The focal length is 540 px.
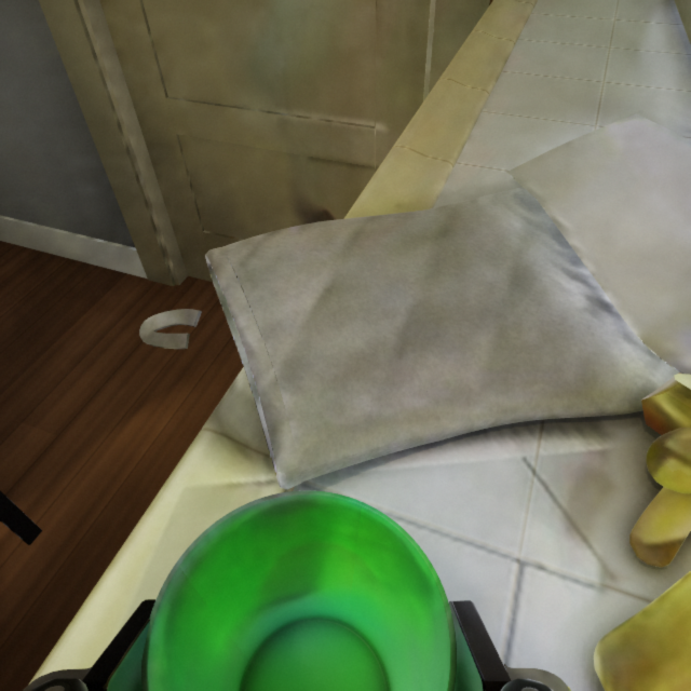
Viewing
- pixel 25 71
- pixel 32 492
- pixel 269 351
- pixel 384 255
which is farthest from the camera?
pixel 25 71

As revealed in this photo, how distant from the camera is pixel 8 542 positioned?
1199mm

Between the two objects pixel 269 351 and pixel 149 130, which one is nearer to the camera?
pixel 269 351

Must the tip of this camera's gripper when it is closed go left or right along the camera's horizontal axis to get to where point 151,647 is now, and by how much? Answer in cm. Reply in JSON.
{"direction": "left", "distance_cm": 3.7}

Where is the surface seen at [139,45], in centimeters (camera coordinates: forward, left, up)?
(126.7, 48.7, 71.0)

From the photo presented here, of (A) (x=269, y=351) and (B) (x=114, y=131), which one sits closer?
(A) (x=269, y=351)

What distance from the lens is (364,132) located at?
1.207 metres

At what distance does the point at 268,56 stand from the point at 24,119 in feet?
2.690

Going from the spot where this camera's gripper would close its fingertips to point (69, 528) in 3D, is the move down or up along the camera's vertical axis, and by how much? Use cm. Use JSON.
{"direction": "down", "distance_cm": 33.6}

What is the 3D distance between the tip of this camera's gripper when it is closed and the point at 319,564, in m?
0.027

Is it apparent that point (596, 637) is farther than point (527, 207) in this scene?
No

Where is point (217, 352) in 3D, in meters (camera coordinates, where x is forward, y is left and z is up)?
(1.574, 0.376, -0.021)

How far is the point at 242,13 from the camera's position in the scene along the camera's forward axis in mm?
1132

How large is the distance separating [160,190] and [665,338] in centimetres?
156.2

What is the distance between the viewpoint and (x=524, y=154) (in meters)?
0.473

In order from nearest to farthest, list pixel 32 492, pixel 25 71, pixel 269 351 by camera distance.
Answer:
pixel 269 351
pixel 32 492
pixel 25 71

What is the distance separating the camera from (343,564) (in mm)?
181

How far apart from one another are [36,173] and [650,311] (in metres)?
1.861

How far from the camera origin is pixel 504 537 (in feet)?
0.785

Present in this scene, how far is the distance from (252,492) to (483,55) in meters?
0.582

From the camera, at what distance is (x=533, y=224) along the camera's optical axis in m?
0.370

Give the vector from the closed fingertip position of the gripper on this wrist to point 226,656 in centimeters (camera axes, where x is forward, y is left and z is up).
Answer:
(2.3, 3.0, -2.5)

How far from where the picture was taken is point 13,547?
1.190 metres

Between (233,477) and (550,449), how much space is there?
157 millimetres

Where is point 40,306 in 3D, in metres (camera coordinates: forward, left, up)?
(1.743, 0.993, 0.128)

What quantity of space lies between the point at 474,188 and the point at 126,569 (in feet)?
1.202

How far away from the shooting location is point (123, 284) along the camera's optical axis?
180.3 cm
